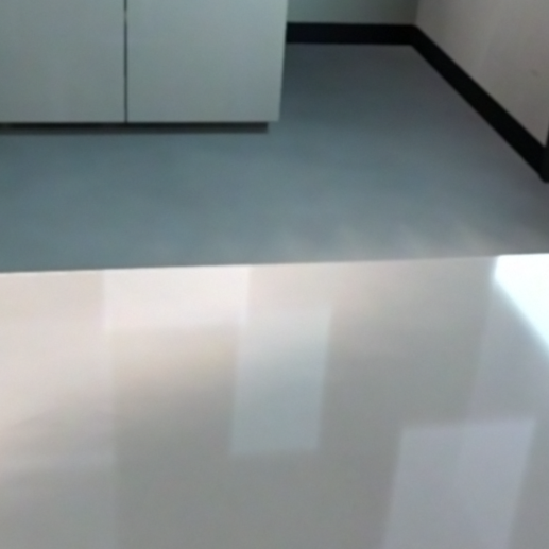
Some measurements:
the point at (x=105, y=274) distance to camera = 85.8 cm
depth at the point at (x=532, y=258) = 93.4 cm
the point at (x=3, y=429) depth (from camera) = 67.5 cm
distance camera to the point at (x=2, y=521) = 60.2 cm
